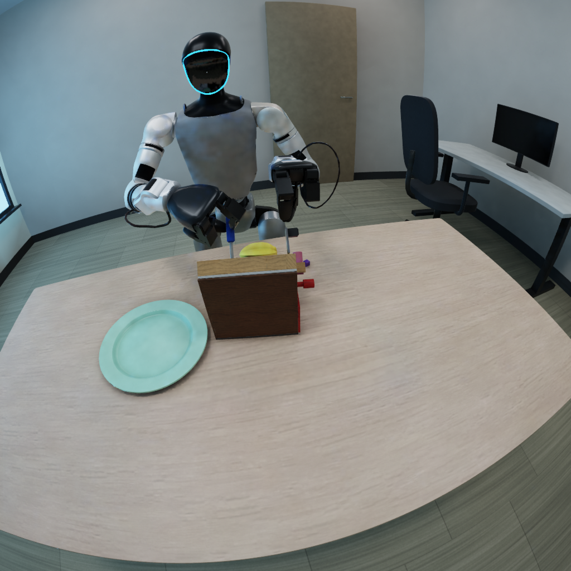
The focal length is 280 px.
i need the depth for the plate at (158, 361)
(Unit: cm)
50.2
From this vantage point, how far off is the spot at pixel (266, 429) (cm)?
40.4
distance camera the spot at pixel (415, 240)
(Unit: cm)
82.1
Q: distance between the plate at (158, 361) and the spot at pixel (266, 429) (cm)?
25.0
